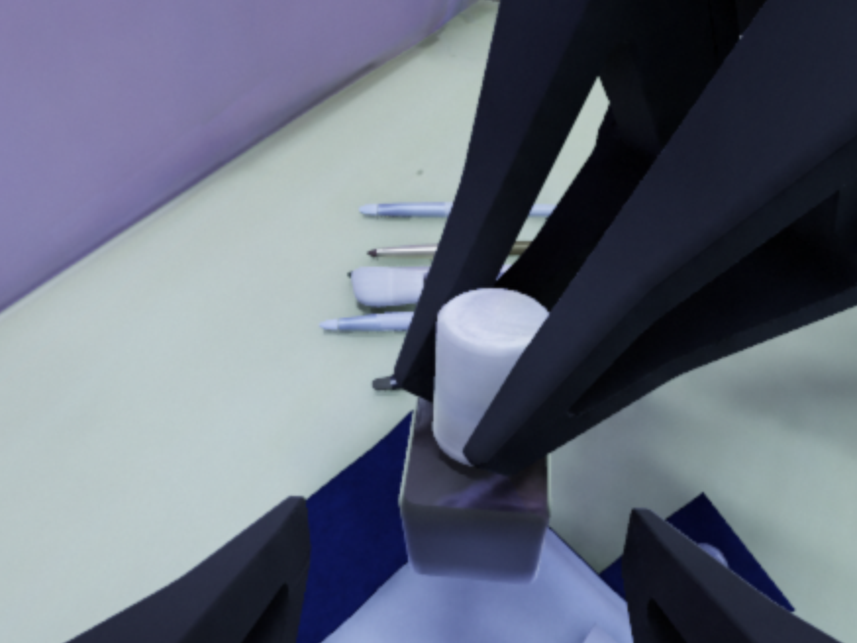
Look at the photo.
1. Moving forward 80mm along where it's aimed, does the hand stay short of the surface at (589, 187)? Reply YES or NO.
NO
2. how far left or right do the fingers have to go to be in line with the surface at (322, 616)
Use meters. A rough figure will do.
left 0.04m
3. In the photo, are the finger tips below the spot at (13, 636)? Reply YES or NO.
NO
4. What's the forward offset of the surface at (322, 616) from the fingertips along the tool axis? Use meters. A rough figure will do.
about 0.05m
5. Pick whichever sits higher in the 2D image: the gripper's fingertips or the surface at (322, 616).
the gripper's fingertips
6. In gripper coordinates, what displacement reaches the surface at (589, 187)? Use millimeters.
right 22mm; up 53mm; forward 35mm
